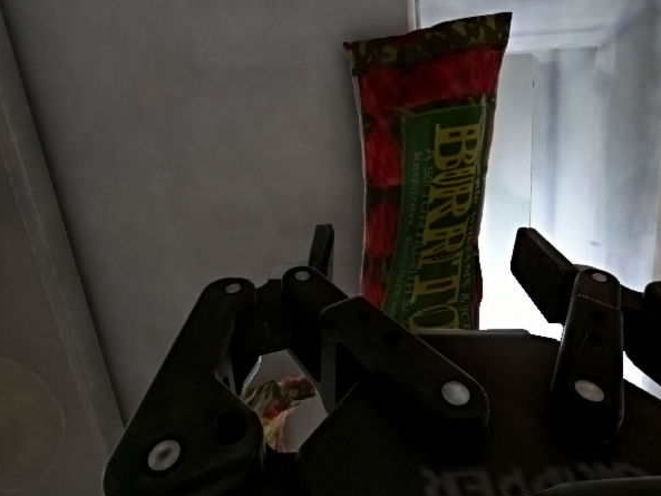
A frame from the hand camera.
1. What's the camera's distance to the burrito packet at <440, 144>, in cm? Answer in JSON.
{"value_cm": 15.3}
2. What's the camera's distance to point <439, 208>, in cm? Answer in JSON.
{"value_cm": 16.1}
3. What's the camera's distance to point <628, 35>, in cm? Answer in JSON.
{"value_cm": 26.9}
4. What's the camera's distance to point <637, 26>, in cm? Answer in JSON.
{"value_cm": 26.2}
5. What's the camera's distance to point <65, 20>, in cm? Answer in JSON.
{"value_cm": 18.9}
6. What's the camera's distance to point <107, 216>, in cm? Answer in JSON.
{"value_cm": 22.5}
